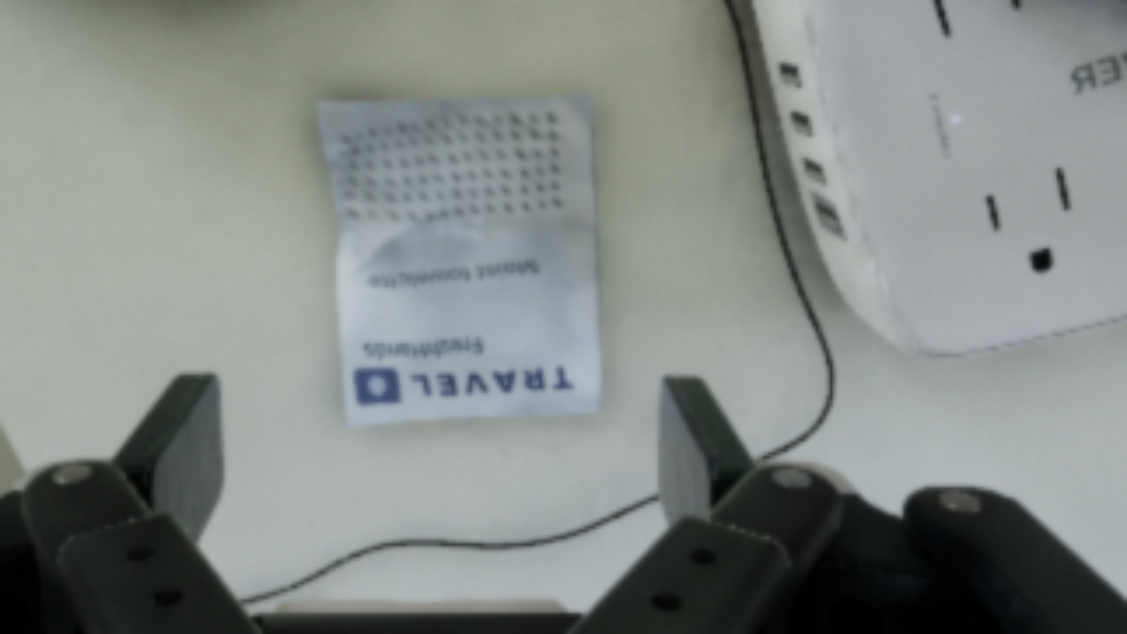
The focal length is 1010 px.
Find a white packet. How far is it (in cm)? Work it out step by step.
Pixel: (428, 222)
Endpoints: (456, 98), (468, 416)
Size in the image = sqrt((468 - 456)^2 + (416 - 98)^2) = 318 px
True size ≈ 7.4 cm
Distance = focal length * true size / size in the image = 1010 * 7.4 / 318 = 23.5 cm
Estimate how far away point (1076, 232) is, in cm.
19.2
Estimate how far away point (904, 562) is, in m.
0.12
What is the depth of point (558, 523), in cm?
24.7
